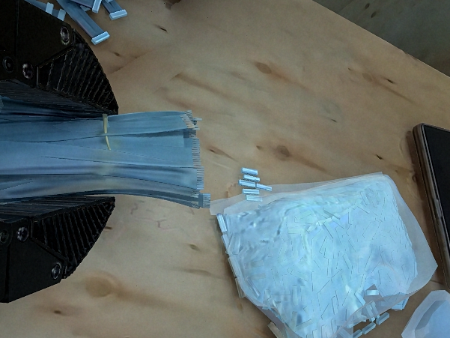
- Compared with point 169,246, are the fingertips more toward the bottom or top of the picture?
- The fingertips are closer to the top edge than point 169,246.
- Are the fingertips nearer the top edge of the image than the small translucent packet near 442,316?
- Yes.
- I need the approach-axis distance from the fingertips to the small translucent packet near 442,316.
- In the gripper's forward direction, the gap from the tips to the small translucent packet near 442,316 measures 0.160 meters.
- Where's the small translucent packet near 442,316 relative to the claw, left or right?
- Relative to the end effector, the small translucent packet near 442,316 falls on the right.
